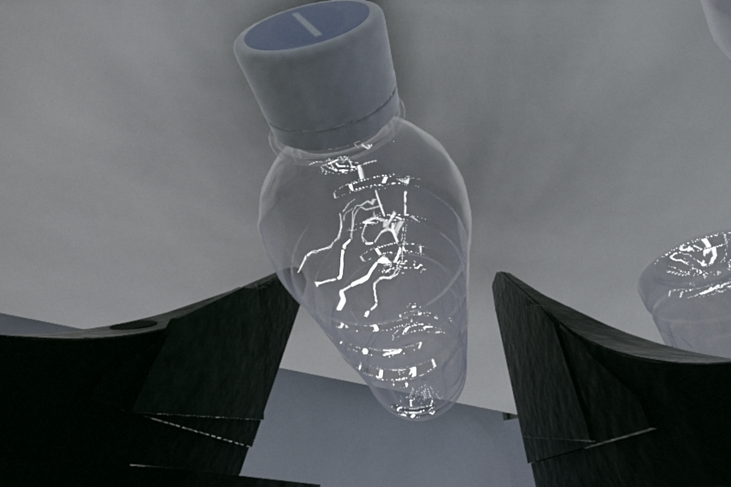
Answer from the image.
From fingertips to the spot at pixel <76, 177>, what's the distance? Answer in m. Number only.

0.145

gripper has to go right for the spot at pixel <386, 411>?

nope

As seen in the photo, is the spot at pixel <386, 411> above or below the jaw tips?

below

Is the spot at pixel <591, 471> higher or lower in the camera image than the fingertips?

lower

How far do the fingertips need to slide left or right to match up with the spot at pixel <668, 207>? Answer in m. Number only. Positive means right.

0.118

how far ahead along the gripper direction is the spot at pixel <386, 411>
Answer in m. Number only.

0.013

